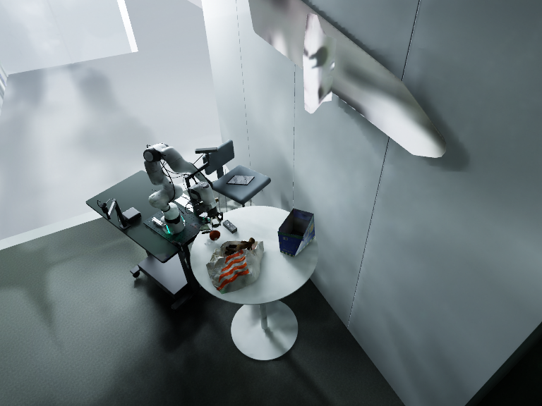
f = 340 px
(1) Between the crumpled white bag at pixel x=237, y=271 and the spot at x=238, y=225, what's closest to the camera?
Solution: the crumpled white bag at pixel x=237, y=271
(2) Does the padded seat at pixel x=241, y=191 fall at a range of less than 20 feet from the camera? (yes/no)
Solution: Yes.
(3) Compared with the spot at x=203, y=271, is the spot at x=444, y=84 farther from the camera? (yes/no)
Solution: No.
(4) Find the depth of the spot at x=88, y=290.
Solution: I'd say 11.6 feet.
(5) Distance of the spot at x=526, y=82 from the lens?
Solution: About 3.8 feet from the camera.
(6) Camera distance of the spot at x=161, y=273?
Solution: 11.2 feet.
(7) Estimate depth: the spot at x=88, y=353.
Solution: Maybe 9.9 feet.
